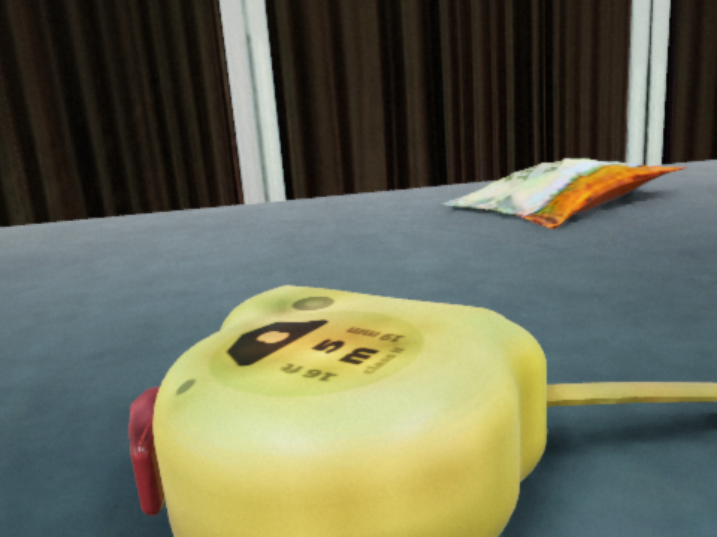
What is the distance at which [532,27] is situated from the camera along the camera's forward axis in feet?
2.728

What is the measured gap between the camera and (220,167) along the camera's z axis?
787mm

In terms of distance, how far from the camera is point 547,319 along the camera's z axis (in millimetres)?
215

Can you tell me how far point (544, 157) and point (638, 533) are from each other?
81.7 centimetres

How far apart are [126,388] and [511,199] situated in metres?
0.265

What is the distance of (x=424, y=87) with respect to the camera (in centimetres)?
81.4

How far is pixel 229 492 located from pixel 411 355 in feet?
0.118

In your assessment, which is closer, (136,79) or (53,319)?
(53,319)

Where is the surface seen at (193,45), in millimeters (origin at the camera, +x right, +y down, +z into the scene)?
(-189, -256, 756)

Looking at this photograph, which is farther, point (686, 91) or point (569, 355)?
point (686, 91)

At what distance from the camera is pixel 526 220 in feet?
1.199

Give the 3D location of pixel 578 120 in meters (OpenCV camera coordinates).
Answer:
(0.302, -0.204, 0.878)

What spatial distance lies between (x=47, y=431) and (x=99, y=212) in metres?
0.761

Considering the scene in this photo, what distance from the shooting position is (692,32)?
85.7cm

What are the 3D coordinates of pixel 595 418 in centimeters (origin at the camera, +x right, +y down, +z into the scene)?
(5.6, 3.6, 15.2)

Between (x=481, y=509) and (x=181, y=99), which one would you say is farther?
(x=181, y=99)

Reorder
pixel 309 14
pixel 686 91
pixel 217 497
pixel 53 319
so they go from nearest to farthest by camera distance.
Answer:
pixel 217 497, pixel 53 319, pixel 309 14, pixel 686 91

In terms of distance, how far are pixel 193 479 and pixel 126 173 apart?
806mm

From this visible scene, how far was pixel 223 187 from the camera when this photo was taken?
2.600 feet

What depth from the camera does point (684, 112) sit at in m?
0.885

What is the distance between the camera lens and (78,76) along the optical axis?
0.830m

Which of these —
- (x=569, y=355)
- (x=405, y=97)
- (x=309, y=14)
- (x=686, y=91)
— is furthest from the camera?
(x=686, y=91)

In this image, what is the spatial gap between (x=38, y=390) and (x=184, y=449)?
0.120 meters
